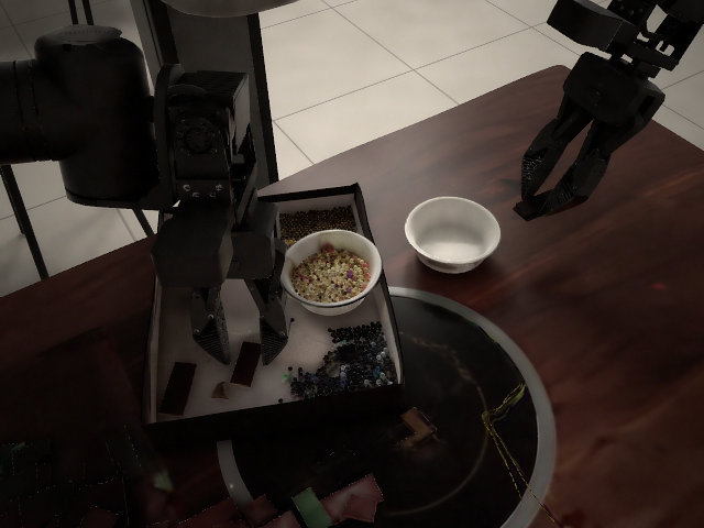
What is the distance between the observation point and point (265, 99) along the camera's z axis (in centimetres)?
96.1

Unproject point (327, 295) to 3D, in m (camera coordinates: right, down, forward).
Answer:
(-0.026, 0.033, 0.680)

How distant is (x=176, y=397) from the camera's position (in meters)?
0.626

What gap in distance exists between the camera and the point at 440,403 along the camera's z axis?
62.8cm

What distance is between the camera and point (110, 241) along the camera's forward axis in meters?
1.824

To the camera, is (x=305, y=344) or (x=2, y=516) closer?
(x=2, y=516)

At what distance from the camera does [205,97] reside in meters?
0.466

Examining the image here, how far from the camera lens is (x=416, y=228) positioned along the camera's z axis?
2.479 ft

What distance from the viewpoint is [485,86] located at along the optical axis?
2.343m

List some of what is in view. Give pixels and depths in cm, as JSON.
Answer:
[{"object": "white bowl", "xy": [373, 254], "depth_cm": 69.6}, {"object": "dark brown strip", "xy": [243, 377], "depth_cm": 64.1}, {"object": "white round container", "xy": [470, 224], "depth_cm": 77.1}, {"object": "stool", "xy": [22, 213], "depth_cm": 150.2}]

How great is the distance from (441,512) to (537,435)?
0.397ft

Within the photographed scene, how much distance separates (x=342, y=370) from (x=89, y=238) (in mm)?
1413

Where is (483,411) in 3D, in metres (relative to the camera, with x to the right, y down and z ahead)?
(0.128, 0.144, 0.621)

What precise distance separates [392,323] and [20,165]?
1.828m

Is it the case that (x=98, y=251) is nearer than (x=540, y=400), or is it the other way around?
(x=540, y=400)

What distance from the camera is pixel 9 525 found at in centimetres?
54.1

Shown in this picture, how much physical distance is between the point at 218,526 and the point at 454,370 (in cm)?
27.1

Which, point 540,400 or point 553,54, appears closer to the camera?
point 540,400
